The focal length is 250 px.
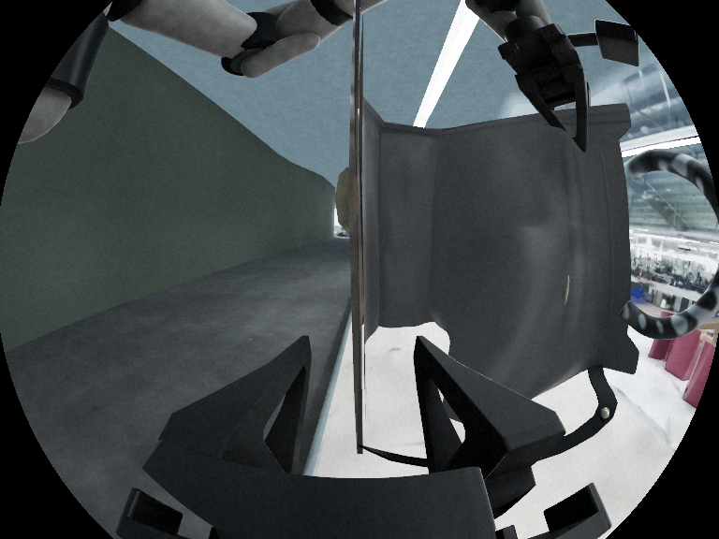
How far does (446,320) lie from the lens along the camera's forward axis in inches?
7.50

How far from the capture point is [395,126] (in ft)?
0.692

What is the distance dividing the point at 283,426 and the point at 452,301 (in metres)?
0.152

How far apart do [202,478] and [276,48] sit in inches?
14.45

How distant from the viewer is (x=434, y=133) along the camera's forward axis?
218 millimetres

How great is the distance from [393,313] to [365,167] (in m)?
0.132

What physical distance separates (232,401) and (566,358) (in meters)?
0.178

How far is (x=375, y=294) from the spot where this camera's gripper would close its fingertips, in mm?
108

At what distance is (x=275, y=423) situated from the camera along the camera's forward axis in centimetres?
8.5

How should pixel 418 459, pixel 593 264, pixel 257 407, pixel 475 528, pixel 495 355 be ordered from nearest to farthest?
pixel 475 528 < pixel 257 407 < pixel 418 459 < pixel 495 355 < pixel 593 264

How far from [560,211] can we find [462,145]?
0.342 feet

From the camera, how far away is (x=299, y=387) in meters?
0.097

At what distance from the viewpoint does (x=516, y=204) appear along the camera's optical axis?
169 millimetres

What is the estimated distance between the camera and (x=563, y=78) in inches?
4.52

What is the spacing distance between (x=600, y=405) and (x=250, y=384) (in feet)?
0.628

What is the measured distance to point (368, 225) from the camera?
0.680 ft

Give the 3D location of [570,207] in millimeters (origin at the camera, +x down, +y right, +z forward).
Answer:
(-49, 166, 145)

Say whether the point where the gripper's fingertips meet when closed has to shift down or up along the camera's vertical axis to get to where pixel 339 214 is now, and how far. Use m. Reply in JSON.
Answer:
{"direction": "up", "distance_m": 0.061}

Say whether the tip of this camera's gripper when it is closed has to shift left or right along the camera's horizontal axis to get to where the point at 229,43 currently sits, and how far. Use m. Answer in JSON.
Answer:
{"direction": "left", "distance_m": 0.152}

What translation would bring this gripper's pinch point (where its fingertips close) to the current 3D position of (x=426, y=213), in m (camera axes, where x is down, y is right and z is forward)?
(-0.089, 0.061, 0.112)

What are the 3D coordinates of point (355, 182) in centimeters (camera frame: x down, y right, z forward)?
(-4.0, -0.2, 11.2)

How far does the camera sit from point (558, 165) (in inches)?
5.85

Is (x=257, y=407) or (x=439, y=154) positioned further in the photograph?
(x=439, y=154)

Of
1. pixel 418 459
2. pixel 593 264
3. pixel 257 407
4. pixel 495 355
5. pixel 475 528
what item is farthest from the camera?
pixel 593 264

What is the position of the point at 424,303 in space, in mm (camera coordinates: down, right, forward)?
(32, 61, 231)

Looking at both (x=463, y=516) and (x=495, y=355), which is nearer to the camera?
(x=463, y=516)

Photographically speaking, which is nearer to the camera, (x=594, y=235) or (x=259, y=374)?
(x=259, y=374)
